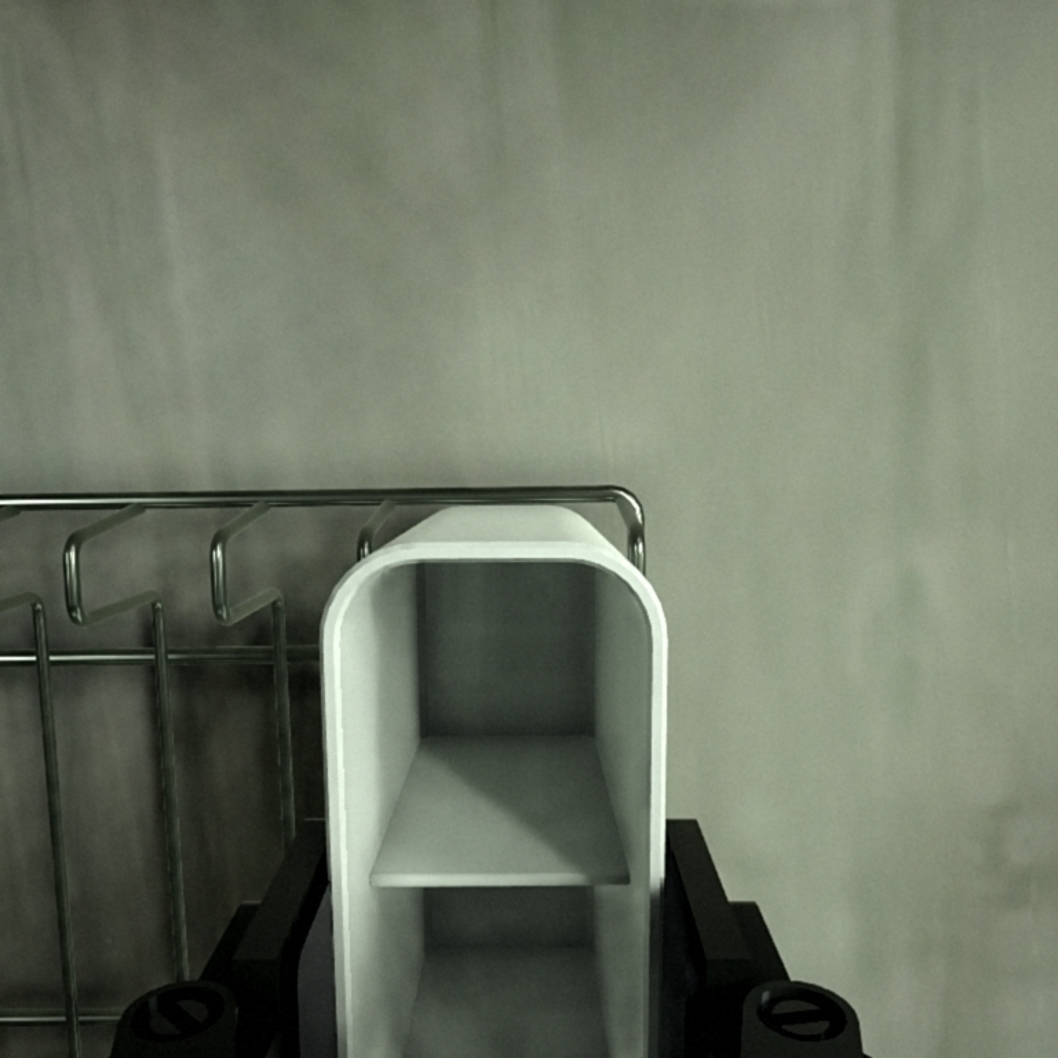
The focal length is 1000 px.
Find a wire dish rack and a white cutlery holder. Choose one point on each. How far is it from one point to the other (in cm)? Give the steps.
Wire dish rack: pixel (571, 493), depth ≈ 20.2 cm
White cutlery holder: pixel (557, 864), depth ≈ 15.2 cm
Gap in the image plane ≈ 5.8 cm
Depth gap = 20.2 − 15.2 = 5.0 cm
Distance = √(gap in the image plane² + depth gap²) = √(5.8² + 5.0²) = 7.7 cm
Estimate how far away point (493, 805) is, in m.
0.174
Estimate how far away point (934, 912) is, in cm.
23.8
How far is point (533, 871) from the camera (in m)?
0.150
